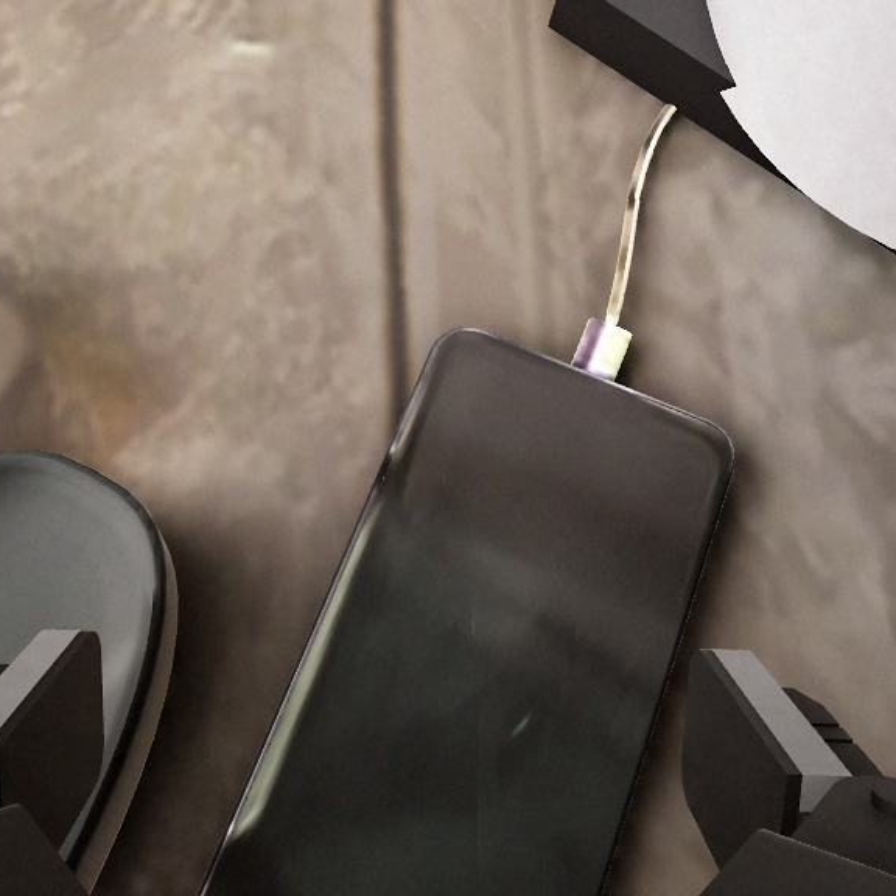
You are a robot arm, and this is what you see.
For the TCP to reach the white charging cable, what translation is needed in the TCP frame in millimeters?

45 millimeters to the right / 40 millimeters up / 105 millimeters forward

How far from the tips of my gripper is the black phone at (451, 576) in millimeters?

74 millimeters

Camera view: the surface at (346, 437) left or right of the gripper?

left

